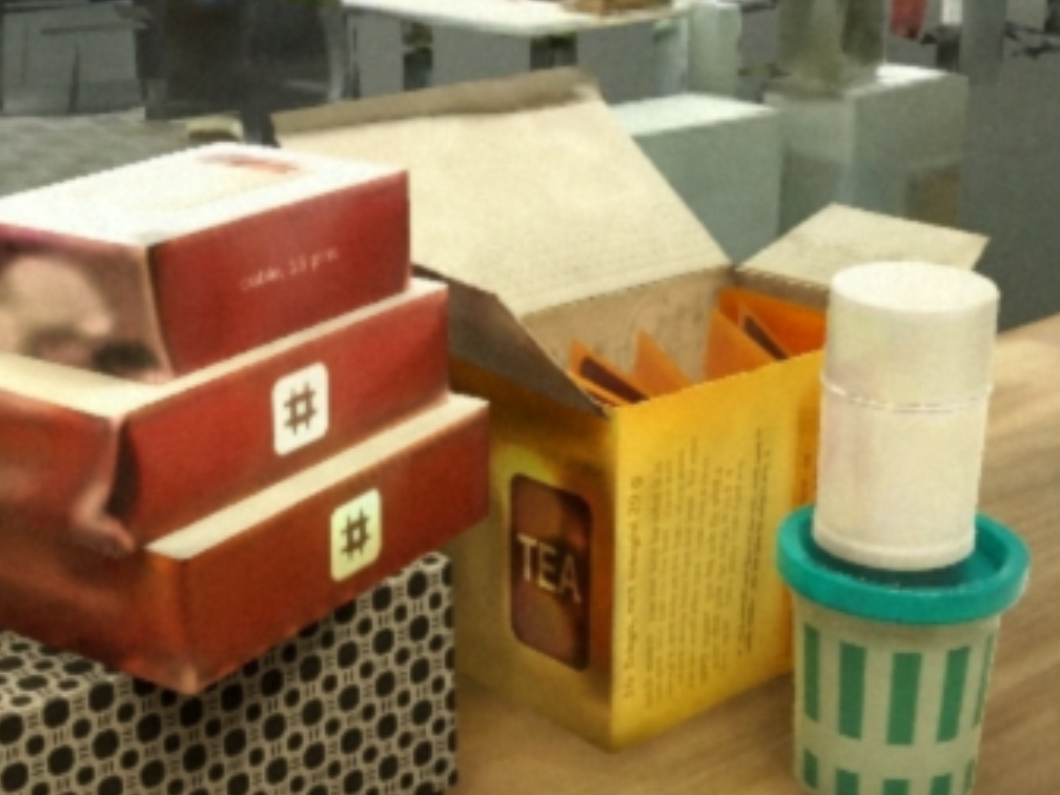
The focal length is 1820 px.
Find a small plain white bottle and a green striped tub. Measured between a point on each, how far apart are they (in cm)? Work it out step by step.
Small plain white bottle: at (906, 493), depth: about 35.4 cm
Green striped tub: at (900, 752), depth: about 36.8 cm
Gap across the image: about 5.3 cm
Depth gap = 36.8 - 35.4 = 1.4 cm
Total distance = sqrt(gap across the image^2 + depth gap^2) = sqrt(5.3^2 + 1.4^2) = 5.5 cm
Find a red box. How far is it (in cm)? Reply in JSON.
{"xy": [80, 594], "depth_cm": 31.5}
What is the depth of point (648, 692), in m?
0.41
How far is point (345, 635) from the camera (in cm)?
34.3
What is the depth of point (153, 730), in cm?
32.0
